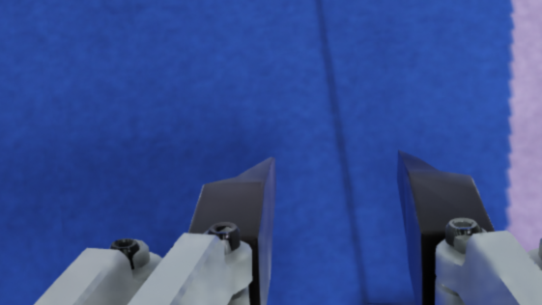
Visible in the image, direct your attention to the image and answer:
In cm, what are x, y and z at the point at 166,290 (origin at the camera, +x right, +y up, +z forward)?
(-1.3, -1.7, 11.6)

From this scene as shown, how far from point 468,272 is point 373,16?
136 mm

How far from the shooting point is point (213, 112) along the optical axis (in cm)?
25.5

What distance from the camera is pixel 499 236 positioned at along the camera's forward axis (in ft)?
0.41

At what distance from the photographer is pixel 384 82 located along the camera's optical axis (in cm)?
25.0

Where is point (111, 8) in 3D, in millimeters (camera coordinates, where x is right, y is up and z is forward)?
(-47, 42, 264)

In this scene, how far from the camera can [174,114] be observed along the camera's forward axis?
25.6cm

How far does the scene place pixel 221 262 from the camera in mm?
133

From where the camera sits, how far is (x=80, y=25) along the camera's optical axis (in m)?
0.27

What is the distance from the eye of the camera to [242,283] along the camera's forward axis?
0.14 m

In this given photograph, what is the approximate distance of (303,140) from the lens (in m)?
0.25

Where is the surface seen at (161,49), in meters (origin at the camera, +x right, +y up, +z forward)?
(-0.031, 0.030, 0.260)

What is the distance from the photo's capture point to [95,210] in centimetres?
25.4
